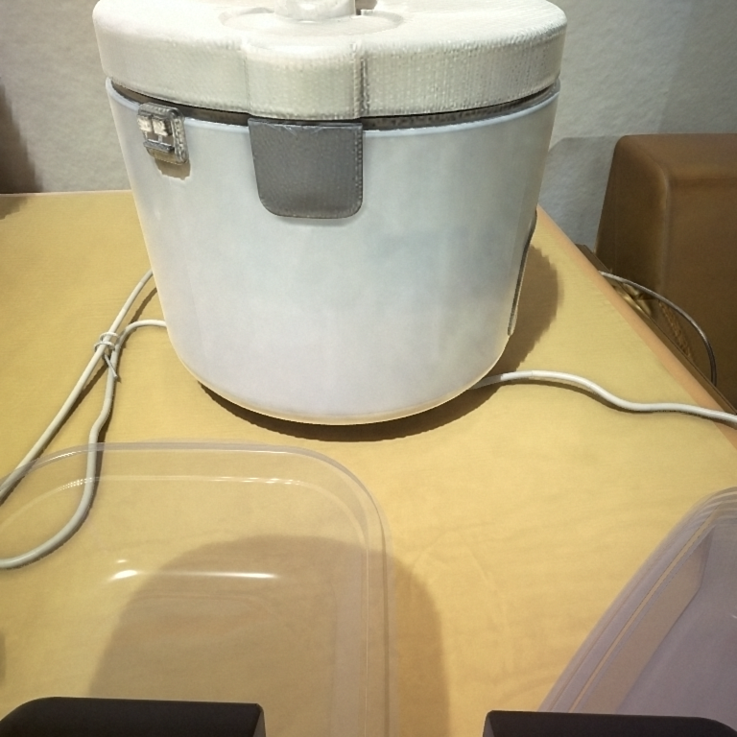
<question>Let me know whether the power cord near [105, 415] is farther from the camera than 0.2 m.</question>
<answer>yes</answer>
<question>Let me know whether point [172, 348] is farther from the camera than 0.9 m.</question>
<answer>no</answer>
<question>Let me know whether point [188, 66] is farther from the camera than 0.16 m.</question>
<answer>yes</answer>
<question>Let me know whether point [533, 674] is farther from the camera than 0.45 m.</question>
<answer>no</answer>
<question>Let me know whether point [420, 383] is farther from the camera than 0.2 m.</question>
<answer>yes</answer>
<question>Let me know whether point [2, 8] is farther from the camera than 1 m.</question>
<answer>no</answer>
